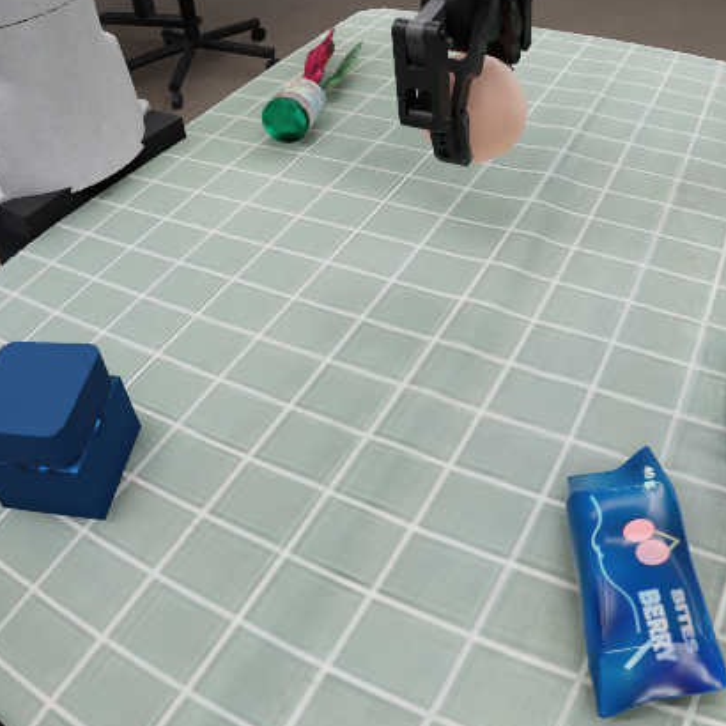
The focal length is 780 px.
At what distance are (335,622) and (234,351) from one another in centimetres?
18.2

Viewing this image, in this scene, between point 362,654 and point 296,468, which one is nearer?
point 362,654

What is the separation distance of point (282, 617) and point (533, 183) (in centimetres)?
36.0

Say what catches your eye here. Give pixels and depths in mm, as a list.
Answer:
- blue block [45,454]: 333 mm
- blue snack packet [659,622]: 273 mm
- colourful toy [303,101]: 606 mm

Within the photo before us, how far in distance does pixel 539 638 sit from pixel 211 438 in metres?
0.19

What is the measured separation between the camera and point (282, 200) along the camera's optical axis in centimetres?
55.5

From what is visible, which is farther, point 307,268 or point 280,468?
point 307,268

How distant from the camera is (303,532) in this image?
351 mm

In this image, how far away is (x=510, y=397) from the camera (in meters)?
0.40

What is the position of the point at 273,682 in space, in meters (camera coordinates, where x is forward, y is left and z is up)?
(0.299, 0.037, -0.131)

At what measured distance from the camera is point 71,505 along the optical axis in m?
0.36

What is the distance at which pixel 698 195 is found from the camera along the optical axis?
1.696 feet

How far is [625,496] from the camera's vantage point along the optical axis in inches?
12.52

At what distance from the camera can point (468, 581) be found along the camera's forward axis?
32.5 cm

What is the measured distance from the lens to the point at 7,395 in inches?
13.55

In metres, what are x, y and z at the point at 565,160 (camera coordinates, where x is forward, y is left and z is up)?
(0.562, -0.153, 0.153)

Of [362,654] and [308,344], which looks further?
[308,344]

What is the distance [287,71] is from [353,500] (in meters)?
0.51
